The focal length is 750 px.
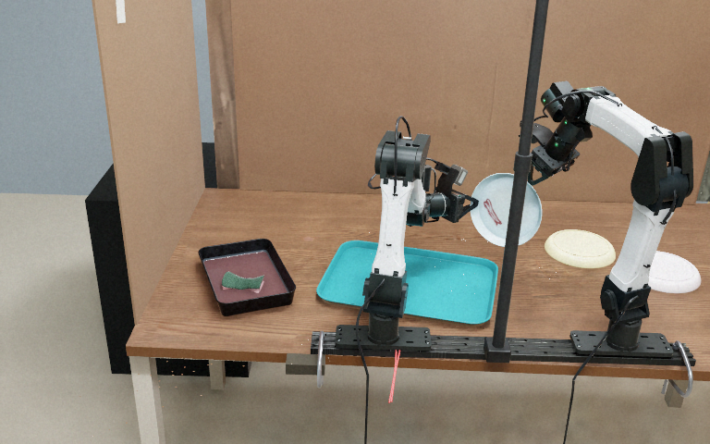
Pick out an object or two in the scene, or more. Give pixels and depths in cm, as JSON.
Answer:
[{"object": "plate", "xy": [593, 256], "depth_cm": 190.6}, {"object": "black tray", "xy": [277, 287], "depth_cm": 176.6}]

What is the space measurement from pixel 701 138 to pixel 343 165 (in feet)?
3.41

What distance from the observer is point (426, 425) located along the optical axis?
2.43 meters

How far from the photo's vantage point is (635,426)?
244.9 centimetres

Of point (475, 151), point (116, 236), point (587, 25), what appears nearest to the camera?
point (587, 25)

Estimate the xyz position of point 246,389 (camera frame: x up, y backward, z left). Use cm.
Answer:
(-57.6, -256.1, 37.3)

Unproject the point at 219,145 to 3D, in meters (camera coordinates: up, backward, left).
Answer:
(0.225, -2.203, 0.400)

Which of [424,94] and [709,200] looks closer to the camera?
[424,94]

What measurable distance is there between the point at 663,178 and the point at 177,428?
5.571ft

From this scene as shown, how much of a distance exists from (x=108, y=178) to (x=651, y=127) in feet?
5.68

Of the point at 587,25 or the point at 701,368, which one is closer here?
the point at 701,368

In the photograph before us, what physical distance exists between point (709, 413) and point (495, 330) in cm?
142.7

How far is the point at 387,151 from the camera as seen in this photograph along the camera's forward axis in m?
1.47

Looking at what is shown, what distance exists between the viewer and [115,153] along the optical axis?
144.9cm

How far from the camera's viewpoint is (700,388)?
8.639 feet

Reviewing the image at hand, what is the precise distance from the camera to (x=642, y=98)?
6.904ft

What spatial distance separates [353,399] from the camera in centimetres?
253.3

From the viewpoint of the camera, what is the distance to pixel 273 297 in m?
1.68
